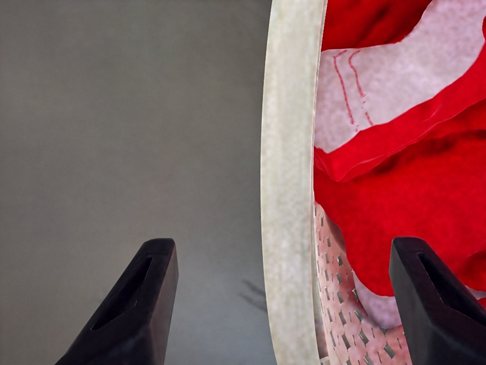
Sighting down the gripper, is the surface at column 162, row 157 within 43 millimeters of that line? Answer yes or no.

No.

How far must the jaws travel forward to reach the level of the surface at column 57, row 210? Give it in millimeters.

Approximately 156 millimeters.

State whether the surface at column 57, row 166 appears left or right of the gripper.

Left.

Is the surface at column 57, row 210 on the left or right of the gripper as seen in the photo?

Left.

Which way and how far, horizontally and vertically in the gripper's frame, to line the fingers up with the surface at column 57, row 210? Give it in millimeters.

Left: 111 millimeters / down: 98 millimeters.

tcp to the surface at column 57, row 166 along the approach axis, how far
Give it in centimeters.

Approximately 16.3 centimeters.

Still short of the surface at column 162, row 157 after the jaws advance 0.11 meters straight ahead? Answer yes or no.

Yes.

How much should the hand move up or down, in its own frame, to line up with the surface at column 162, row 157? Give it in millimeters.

Down: 70 millimeters.

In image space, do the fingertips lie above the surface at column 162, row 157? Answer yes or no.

No.

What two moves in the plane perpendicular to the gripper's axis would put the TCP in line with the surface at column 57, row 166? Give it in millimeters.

Left: 109 millimeters / down: 75 millimeters.

